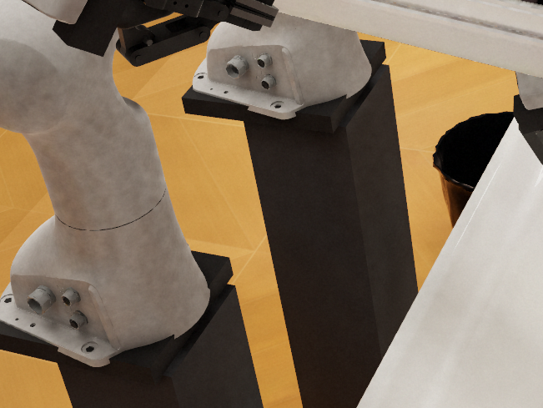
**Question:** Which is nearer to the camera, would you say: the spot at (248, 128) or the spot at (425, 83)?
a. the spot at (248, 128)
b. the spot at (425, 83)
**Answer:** a

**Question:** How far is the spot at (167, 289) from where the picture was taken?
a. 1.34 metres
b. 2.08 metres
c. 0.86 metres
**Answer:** a

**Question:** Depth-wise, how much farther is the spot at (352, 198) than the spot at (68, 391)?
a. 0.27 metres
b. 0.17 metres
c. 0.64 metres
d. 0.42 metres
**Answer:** a

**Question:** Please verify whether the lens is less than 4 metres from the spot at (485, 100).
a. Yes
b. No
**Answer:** a

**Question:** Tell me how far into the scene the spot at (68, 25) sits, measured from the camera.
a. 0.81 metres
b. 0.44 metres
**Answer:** a

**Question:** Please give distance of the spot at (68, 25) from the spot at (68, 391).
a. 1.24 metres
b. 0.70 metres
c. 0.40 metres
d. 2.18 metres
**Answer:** b

